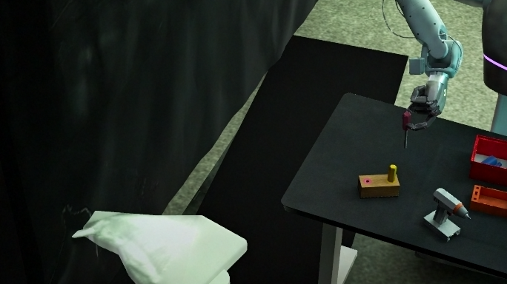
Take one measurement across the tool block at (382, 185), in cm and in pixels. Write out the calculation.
Real span ≈ 12.8 cm
Edges: (357, 187), (399, 185)
Span in pixels = √((399 − 357)² + (187 − 185)²) = 42 px
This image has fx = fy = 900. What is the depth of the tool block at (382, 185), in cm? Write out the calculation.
Depth = focal length × real span / span in pixels = 900 × 12.8 / 42 = 274.3 cm
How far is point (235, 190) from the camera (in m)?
3.79
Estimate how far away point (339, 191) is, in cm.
273.6
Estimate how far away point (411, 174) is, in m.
2.81
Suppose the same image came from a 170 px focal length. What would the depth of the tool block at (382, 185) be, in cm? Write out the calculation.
Depth = focal length × real span / span in pixels = 170 × 12.8 / 42 = 51.8 cm
